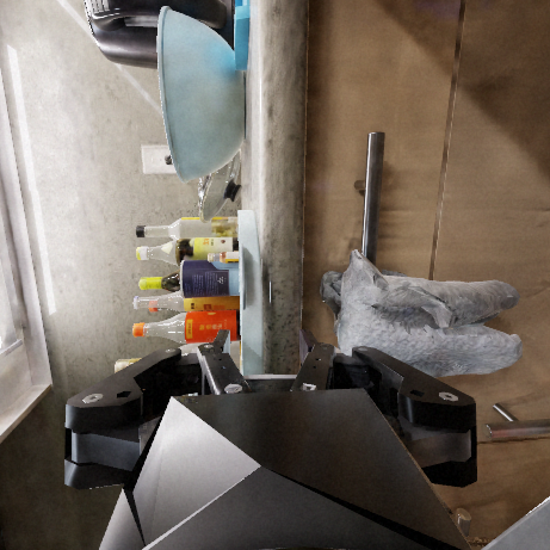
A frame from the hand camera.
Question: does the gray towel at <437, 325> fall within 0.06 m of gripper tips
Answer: No.

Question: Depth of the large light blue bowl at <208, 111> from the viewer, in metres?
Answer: Approx. 0.330 m.

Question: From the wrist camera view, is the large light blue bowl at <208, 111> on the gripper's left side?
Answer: Yes.

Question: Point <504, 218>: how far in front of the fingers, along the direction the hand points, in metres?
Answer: Approx. 0.057 m.

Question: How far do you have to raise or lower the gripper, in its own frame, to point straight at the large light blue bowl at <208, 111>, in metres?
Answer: Up: 0.231 m.

